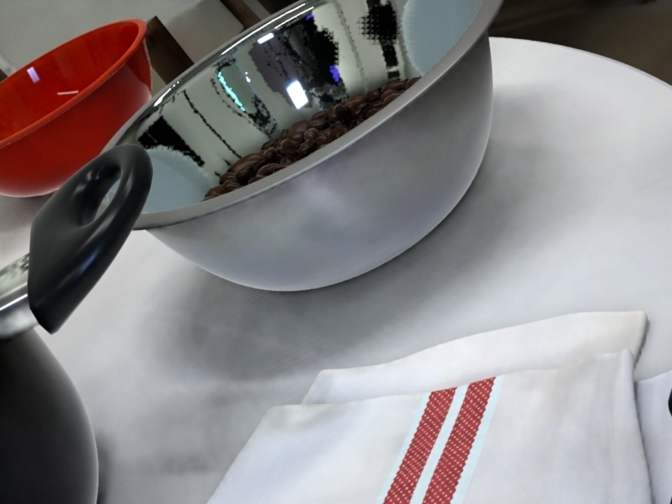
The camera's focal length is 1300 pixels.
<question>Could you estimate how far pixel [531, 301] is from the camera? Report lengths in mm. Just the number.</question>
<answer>463</answer>
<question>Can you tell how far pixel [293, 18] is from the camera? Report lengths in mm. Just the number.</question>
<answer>624</answer>
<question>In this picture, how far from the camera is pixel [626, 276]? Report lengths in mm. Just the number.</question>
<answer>447</answer>
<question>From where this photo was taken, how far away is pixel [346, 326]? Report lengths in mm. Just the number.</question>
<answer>513</answer>
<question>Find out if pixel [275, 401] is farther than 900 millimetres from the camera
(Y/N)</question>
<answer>N</answer>
